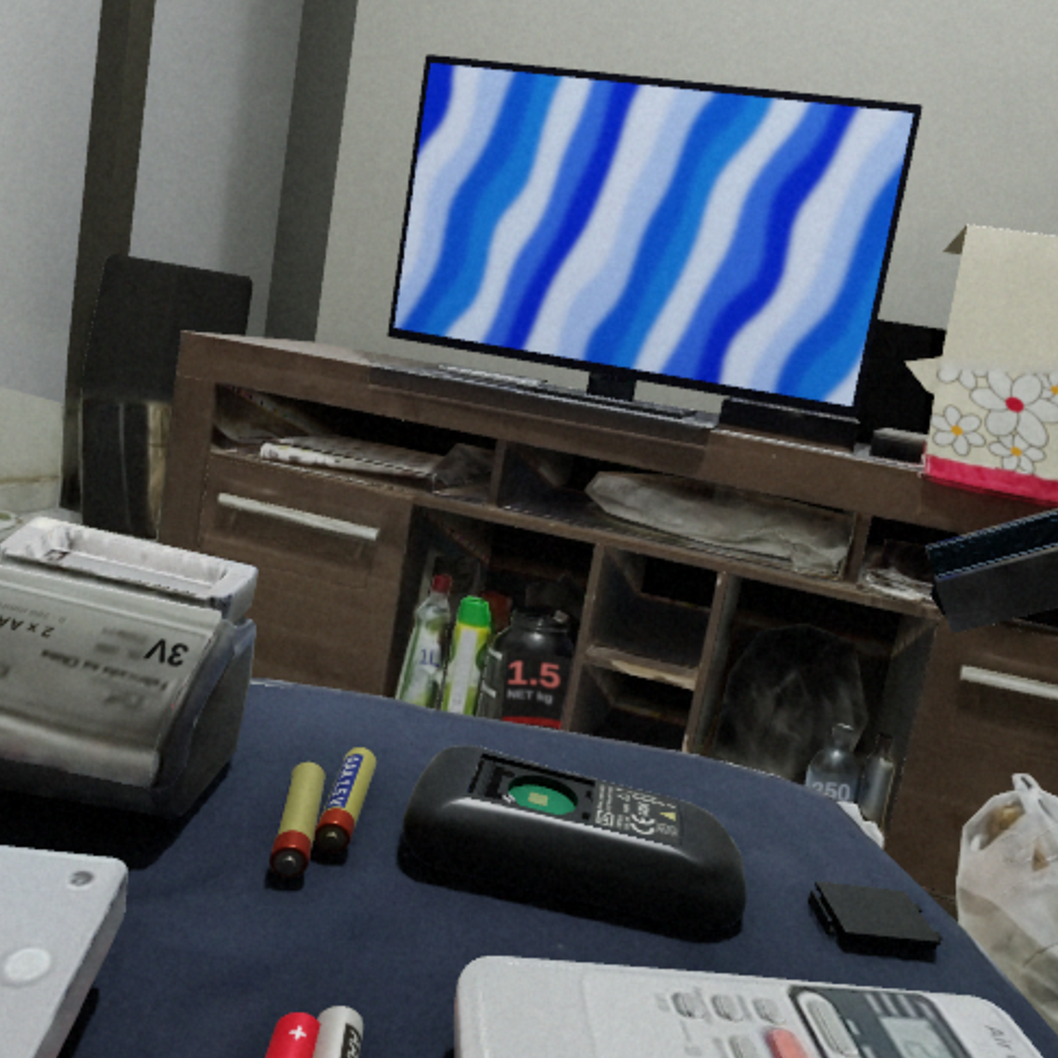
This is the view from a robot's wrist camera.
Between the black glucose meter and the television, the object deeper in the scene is the television.
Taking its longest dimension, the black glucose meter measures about 9 cm.
